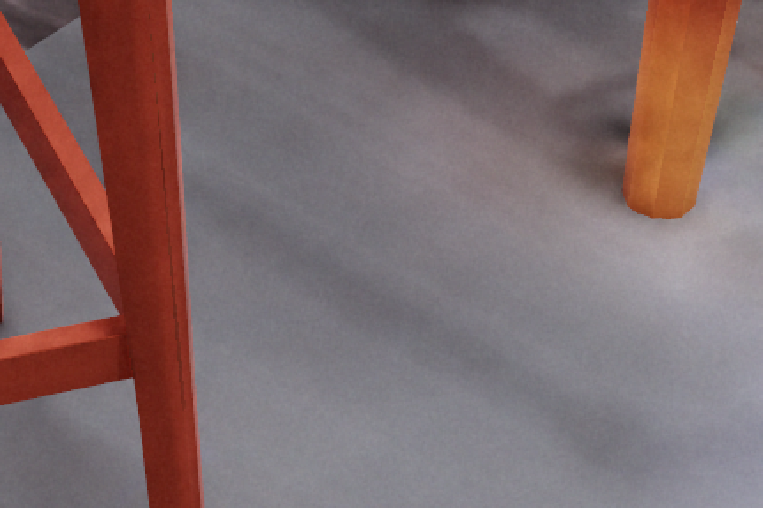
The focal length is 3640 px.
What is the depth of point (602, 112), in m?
2.024
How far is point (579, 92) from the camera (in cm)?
203.7
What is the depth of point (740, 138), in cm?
201.2
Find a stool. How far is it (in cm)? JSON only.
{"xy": [696, 29], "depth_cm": 188.3}
